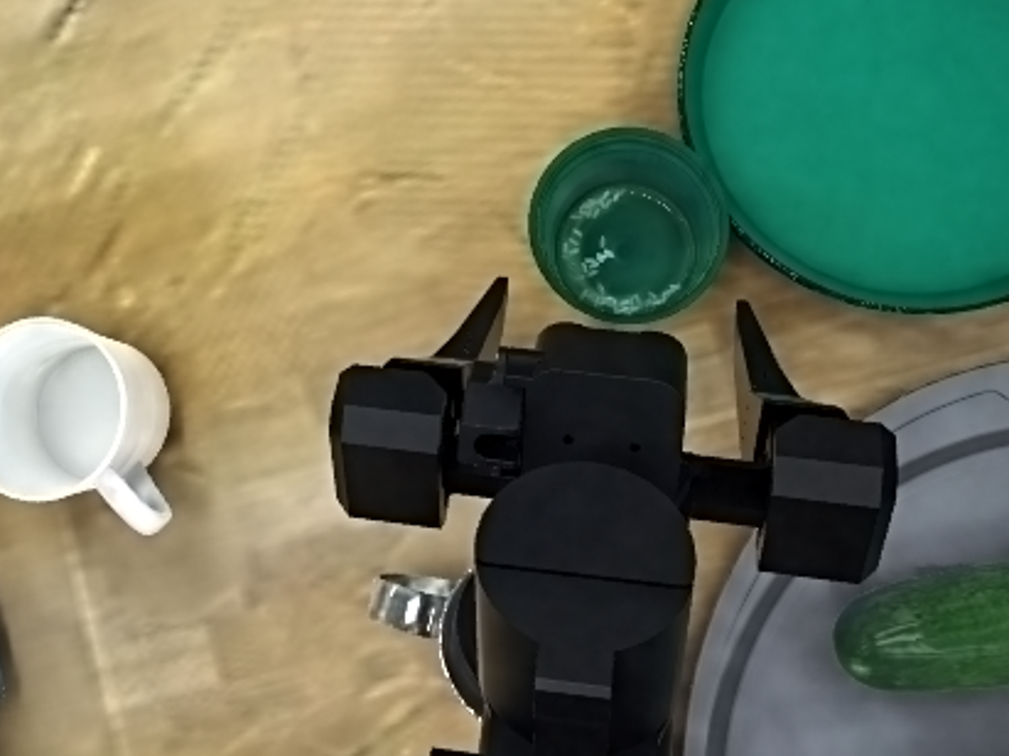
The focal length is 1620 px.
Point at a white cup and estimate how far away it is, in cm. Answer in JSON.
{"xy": [15, 401], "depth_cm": 70.4}
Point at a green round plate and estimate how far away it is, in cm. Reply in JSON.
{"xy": [926, 153], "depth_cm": 66.6}
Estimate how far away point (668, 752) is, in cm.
47.7
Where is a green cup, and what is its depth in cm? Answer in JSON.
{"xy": [597, 207], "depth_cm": 69.8}
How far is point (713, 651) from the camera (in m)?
0.650
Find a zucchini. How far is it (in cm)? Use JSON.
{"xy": [970, 649], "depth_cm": 60.5}
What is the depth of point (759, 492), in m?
0.544
